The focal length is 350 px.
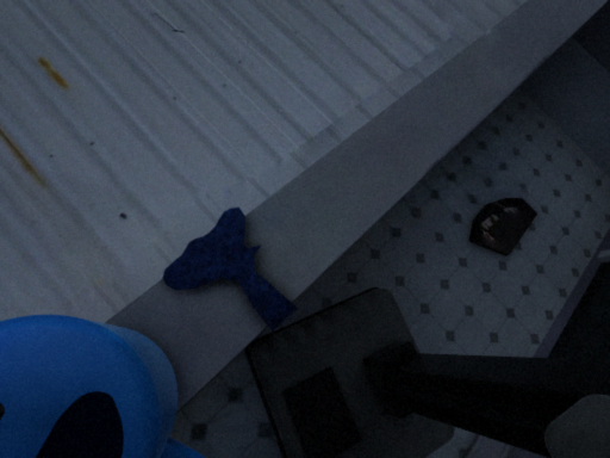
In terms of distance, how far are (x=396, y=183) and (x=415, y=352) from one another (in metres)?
0.67

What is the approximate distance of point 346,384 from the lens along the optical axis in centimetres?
95.0

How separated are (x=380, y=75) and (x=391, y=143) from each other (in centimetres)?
149.3

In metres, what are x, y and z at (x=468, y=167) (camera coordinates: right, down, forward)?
(0.745, -0.279, 1.572)

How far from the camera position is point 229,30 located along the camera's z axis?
168.5 centimetres

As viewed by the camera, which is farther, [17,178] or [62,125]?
[62,125]

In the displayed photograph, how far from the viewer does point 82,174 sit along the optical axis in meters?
1.29

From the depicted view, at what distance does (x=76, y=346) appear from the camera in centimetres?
18.5

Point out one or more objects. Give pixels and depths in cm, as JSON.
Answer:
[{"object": "dark blue cloth", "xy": [223, 253], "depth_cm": 34.4}, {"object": "dark angular slab", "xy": [493, 224], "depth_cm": 147.1}]

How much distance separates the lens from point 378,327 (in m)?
1.02

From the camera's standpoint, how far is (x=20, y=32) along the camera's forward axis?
1.48 m

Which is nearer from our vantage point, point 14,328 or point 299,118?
point 14,328

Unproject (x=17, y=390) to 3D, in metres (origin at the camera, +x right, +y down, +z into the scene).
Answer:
(-0.140, 0.079, 0.169)

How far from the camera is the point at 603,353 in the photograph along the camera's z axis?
1.19 metres

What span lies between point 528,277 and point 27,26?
2403 mm

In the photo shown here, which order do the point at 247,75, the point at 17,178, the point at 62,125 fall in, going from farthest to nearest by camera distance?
the point at 247,75
the point at 62,125
the point at 17,178

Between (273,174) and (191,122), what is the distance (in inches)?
16.45

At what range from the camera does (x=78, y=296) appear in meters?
1.13
